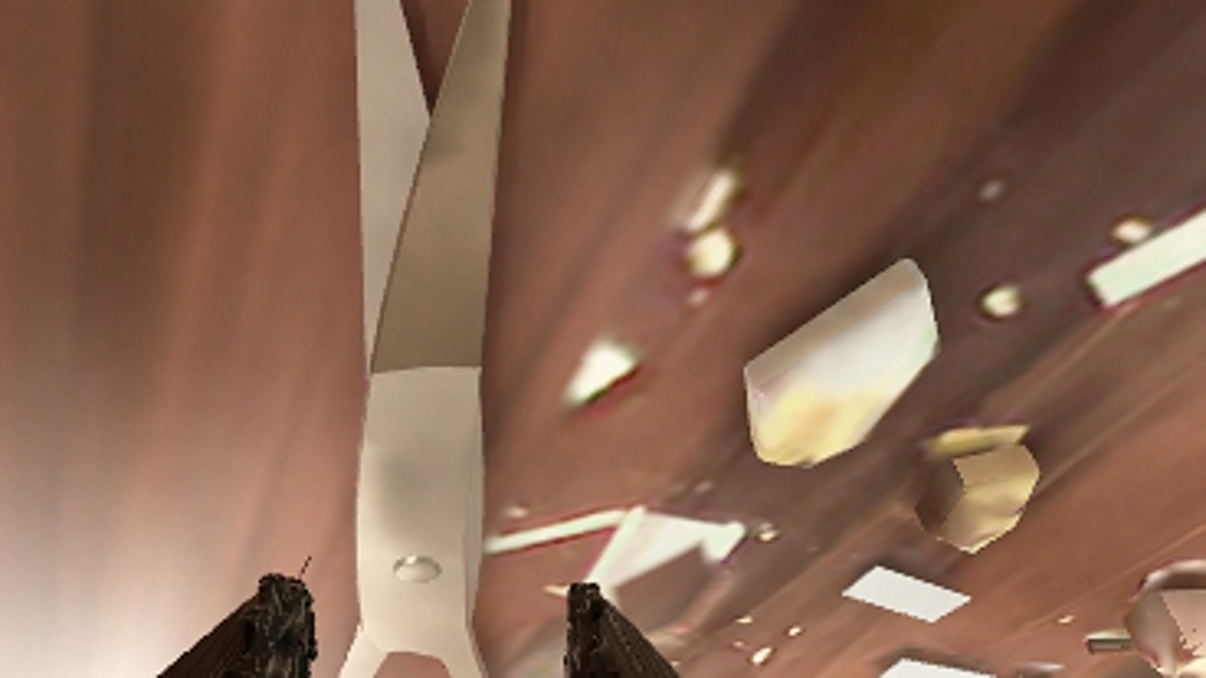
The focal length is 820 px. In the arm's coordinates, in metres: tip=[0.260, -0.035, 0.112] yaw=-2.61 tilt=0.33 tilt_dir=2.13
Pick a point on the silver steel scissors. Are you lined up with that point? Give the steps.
Silver steel scissors: at (401, 486)
Going straight down, the gripper lands at: (444, 485)
Gap right in the image ≈ -0.006 m
Gap up in the image ≈ 0.000 m
Image right, in the arm's axes = (cos(yaw), sin(yaw)) = (cos(-2.61), sin(-2.61)) = (-0.862, -0.507)
Image up, in the arm's axes = (-sin(yaw), cos(yaw)) = (0.507, -0.862)
Move = gap right * image right + gap up * image up = -0.006 * (-0.862, -0.507) + 0.000 * (0.507, -0.862) = (0.005, 0.003) m
Goal = tip + move = (0.260, -0.035) + (0.005, 0.003) = (0.265, -0.032) m
Length of the move = sqrt(0.005^2 + 0.003^2) = 0.006 m
Lined up (within 0.02 m)? 0.006 < 0.02, so yes
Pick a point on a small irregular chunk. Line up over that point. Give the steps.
Small irregular chunk: at (1191, 650)
Going straight down, the gripper lands at: (444, 485)
Gap right in the image ≈ 0.116 m
Gap up in the image ≈ -0.024 m
Image right, in the arm's axes = (cos(yaw), sin(yaw)) = (cos(-2.61), sin(-2.61)) = (-0.862, -0.507)
Image up, in the arm's axes = (-sin(yaw), cos(yaw)) = (0.507, -0.862)
Move = gap right * image right + gap up * image up = 0.116 * (-0.862, -0.507) + (-0.024) * (0.507, -0.862) = (-0.112, -0.038) m
Goal = tip + move = (0.260, -0.035) + (-0.112, -0.038) = (0.148, -0.073) m
Length of the move = sqrt((-0.112)^2 + (-0.038)^2) = 0.118 m
Lined up before moving (within 0.02 m)? 0.118 >= 0.02, so no
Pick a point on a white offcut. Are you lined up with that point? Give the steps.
White offcut: at (935, 604)
Going straight down, the gripper lands at: (444, 485)
Gap right in the image ≈ 0.080 m
Gap up in the image ≈ -0.027 m
Image right, in the arm's axes = (cos(yaw), sin(yaw)) = (cos(-2.61), sin(-2.61)) = (-0.862, -0.507)
Image up, in the arm's axes = (-sin(yaw), cos(yaw)) = (0.507, -0.862)
Move = gap right * image right + gap up * image up = 0.080 * (-0.862, -0.507) + (-0.027) * (0.507, -0.862) = (-0.083, -0.017) m
Goal = tip + move = (0.260, -0.035) + (-0.083, -0.017) = (0.177, -0.052) m
Length of the move = sqrt((-0.083)^2 + (-0.017)^2) = 0.085 m
Lined up (within 0.02 m)? 0.085 >= 0.02, so no
